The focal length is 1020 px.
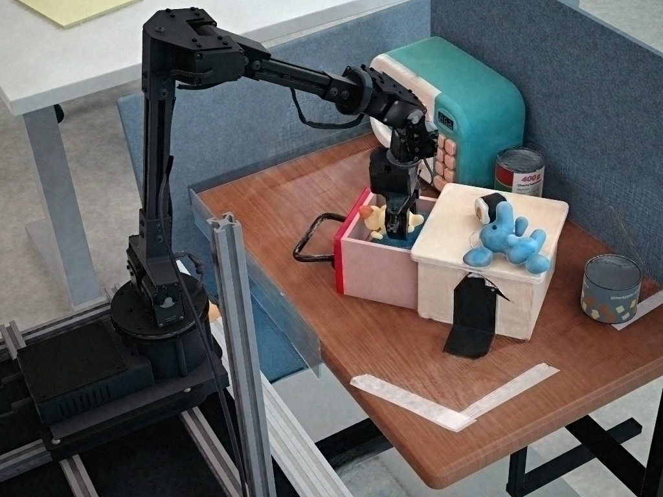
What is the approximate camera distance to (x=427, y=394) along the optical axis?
109.3cm

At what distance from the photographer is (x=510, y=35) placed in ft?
4.29

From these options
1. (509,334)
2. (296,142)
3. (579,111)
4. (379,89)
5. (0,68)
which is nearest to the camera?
(379,89)

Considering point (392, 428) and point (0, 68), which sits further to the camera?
point (0, 68)

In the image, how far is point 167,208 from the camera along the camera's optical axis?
998 millimetres

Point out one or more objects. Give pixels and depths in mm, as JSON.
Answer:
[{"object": "grey tin can", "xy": [608, 293], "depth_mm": 1138}, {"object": "blue plush elephant toy", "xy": [511, 246], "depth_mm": 1086}, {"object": "yellow plush toy", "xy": [372, 213], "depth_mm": 1200}]

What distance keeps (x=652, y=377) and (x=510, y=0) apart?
499mm

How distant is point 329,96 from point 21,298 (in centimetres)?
147.7

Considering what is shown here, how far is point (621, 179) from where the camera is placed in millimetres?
1215

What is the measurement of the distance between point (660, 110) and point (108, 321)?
0.64 meters

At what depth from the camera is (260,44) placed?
0.96m

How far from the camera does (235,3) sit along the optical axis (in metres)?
1.75

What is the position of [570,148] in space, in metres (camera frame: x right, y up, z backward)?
(0.299, 0.125, -1.280)

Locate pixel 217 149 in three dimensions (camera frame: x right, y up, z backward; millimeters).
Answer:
(-160, 139, -1443)

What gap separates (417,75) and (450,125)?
9.4 cm

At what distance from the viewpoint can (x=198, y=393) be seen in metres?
1.08

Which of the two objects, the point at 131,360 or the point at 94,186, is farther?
the point at 94,186

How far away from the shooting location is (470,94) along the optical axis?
51.20 inches
